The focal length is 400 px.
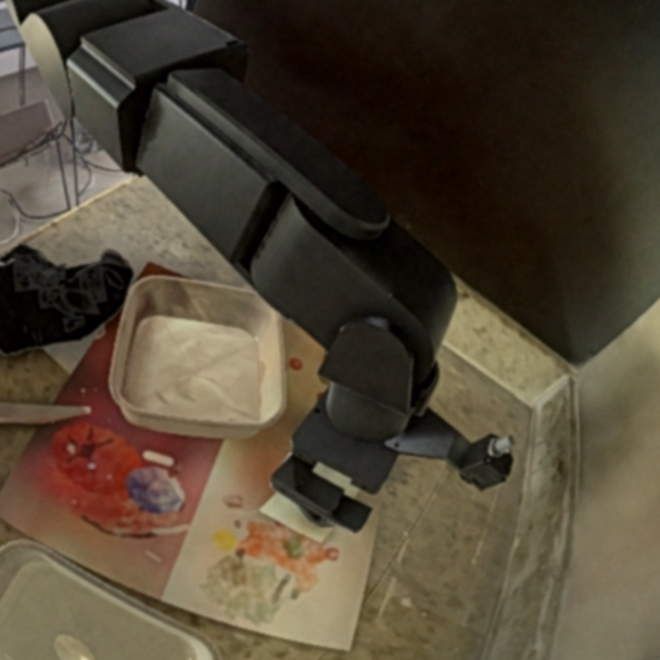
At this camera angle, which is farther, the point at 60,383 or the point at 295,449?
the point at 60,383

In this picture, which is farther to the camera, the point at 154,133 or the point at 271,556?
the point at 271,556

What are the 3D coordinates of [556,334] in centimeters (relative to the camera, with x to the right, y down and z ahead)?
(28.6, 0.8, 45.6)

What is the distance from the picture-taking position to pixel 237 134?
0.594 feet

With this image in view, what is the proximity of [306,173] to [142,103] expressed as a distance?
0.378 ft

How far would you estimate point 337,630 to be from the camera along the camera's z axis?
25.7 centimetres

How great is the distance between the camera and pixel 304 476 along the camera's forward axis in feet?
0.816

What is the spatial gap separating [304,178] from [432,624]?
1.199 ft

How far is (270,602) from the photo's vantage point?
253 mm

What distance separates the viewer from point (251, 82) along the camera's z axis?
40.7 cm

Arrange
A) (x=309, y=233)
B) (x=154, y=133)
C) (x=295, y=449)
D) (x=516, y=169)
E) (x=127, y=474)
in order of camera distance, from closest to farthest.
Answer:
(x=309, y=233), (x=154, y=133), (x=295, y=449), (x=127, y=474), (x=516, y=169)

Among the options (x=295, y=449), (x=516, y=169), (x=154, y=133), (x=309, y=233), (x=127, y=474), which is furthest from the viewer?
(x=516, y=169)

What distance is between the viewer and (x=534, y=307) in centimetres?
44.9

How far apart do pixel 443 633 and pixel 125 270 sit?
46.1cm

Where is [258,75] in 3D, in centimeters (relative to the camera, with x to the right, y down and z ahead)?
(-7.4, -29.5, 39.7)

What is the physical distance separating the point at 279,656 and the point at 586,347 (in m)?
0.469

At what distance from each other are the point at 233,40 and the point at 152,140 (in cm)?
9.0

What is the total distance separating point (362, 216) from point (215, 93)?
0.355ft

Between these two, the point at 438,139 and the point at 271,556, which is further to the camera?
the point at 438,139

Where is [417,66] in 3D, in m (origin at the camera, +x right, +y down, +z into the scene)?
(0.096, -0.257, 0.335)

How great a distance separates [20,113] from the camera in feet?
3.662

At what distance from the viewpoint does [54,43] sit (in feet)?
0.585

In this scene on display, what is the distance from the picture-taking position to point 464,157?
37.9 cm
